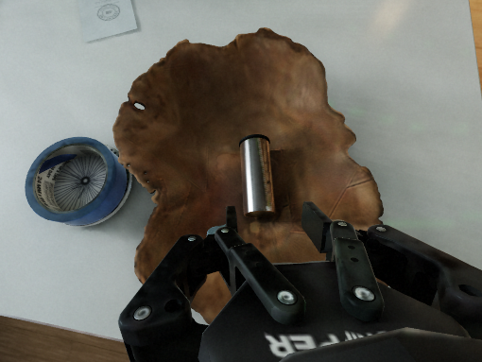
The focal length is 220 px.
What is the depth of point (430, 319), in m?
0.068
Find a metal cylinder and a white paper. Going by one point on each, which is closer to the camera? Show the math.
Metal cylinder: pixel (261, 205), depth: about 20.2 cm
White paper: pixel (109, 16), depth: about 32.7 cm
Compare the depths: 20.2 < 32.7
Closer: metal cylinder
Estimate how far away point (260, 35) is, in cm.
24.7
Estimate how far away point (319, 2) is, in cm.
32.7
